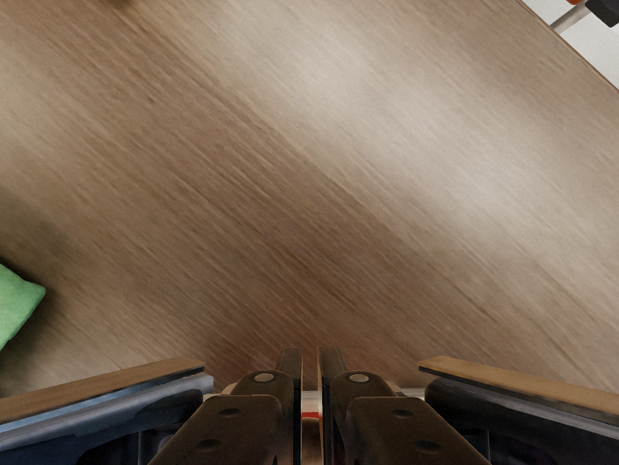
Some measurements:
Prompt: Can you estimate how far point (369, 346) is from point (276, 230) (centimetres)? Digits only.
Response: 6.7

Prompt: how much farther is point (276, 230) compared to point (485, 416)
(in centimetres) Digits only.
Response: 9.8

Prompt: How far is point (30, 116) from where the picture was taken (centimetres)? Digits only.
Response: 15.6

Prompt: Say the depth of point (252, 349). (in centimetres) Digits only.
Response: 16.6

